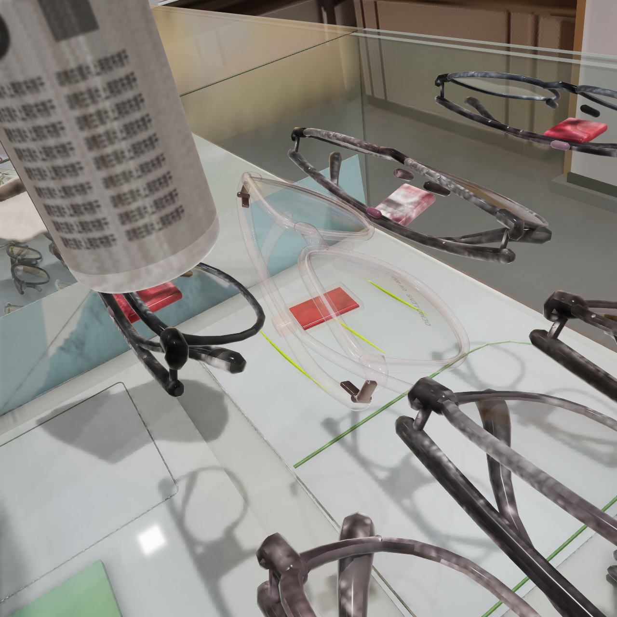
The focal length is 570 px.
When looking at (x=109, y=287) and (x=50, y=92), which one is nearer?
(x=50, y=92)

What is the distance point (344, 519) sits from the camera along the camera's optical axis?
5.15 inches

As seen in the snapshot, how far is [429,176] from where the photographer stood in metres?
0.21

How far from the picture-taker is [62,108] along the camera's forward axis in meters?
0.09

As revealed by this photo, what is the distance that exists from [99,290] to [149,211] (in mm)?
21

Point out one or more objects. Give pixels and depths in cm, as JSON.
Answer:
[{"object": "clear pink eyeglass frames", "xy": [398, 315], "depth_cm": 17.3}, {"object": "black frames", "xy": [193, 311], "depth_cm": 19.4}, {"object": "charcoal eyeglass frames", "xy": [559, 139], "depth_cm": 27.4}, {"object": "mottled grey eyeglass frames", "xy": [533, 229], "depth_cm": 20.5}]

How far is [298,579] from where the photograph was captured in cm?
10.4

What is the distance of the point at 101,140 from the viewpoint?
0.09 m

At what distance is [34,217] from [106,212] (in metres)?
0.26

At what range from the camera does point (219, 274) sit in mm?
229

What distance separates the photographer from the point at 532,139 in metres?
0.28

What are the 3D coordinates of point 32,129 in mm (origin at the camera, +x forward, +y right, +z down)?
(91, -44, -28)

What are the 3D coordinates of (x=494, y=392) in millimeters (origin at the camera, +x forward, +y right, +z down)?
(143, 46, 21)

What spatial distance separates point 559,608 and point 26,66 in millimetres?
132

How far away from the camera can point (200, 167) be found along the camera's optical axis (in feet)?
0.37

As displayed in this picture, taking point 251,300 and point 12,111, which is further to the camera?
point 251,300

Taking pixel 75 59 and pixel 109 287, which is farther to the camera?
pixel 109 287
